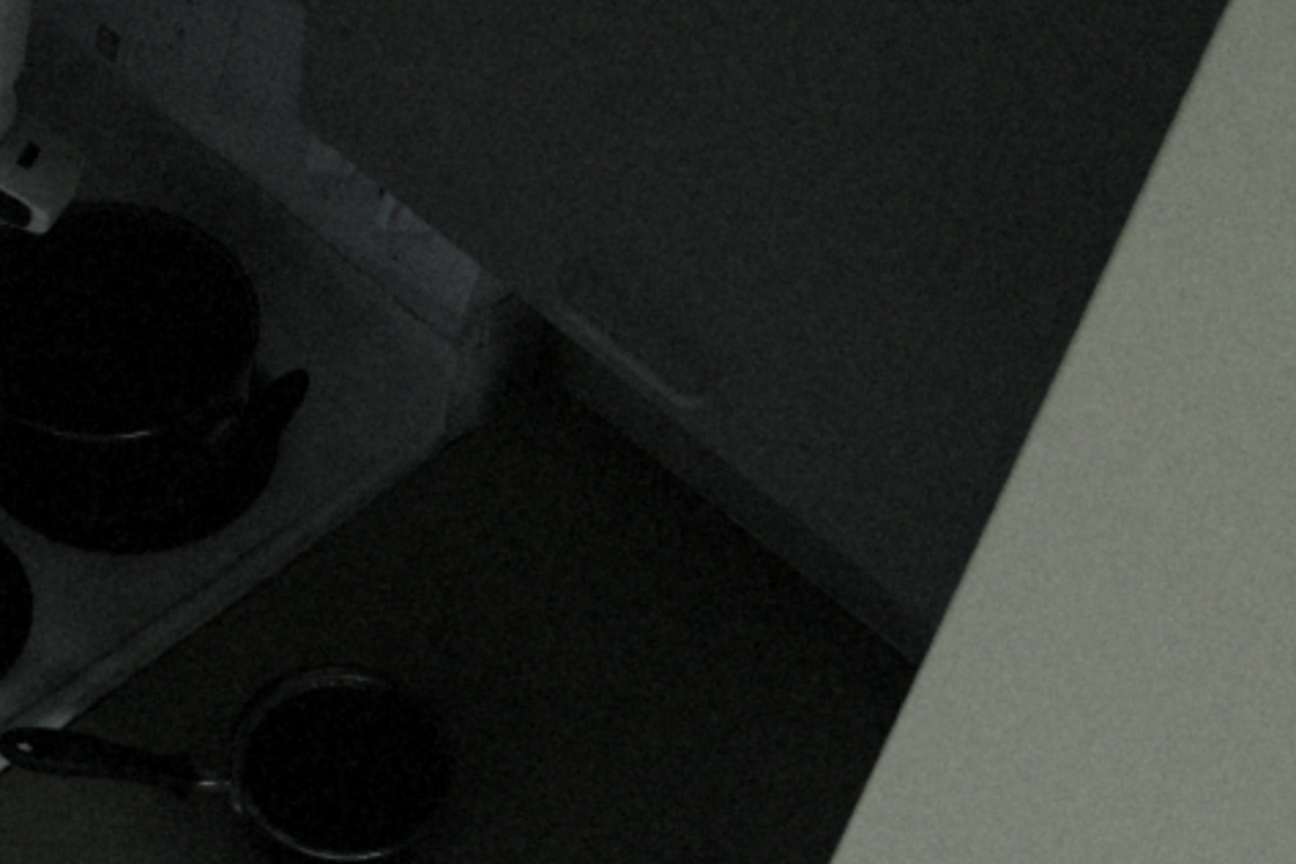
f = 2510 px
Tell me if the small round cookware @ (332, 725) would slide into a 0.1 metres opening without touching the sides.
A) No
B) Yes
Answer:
A
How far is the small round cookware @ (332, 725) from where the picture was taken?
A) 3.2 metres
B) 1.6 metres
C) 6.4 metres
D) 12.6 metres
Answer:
B
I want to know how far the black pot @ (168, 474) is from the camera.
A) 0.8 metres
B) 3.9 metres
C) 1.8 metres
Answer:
C
